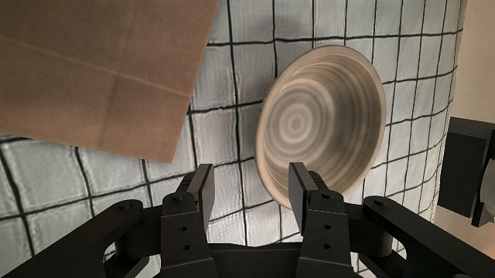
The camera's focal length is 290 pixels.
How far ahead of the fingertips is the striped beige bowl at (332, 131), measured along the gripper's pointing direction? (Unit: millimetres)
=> 127
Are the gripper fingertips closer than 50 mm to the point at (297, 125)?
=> No.
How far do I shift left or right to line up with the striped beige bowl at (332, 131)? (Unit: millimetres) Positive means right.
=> +80
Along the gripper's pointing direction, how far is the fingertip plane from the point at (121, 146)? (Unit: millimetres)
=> 41
